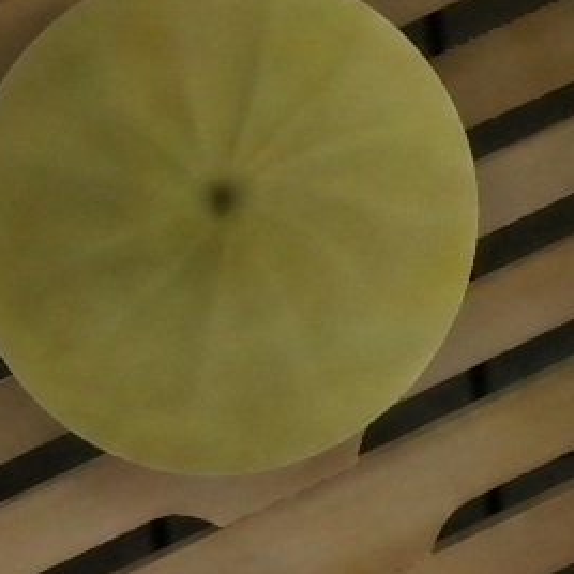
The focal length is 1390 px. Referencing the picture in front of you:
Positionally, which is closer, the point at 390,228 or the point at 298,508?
the point at 390,228

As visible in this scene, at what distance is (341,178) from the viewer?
13.2 cm

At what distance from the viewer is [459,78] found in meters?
0.169

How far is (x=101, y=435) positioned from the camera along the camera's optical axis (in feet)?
0.464

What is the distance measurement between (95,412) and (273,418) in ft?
0.058

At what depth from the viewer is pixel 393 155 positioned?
0.135 m

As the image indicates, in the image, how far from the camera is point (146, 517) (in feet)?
0.567

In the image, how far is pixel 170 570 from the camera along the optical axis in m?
0.174

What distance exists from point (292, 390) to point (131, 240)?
0.021m

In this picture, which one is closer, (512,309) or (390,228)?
(390,228)

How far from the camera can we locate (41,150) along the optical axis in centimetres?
13.3

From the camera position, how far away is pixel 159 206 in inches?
5.10

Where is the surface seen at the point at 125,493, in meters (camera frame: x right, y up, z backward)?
(-0.020, -0.025, -0.172)

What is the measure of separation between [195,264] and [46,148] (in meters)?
0.019

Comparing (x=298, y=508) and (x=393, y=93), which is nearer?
(x=393, y=93)

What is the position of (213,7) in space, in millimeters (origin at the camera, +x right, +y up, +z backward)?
(-7, 28, -135)

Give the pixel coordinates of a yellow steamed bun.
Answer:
(221,266)
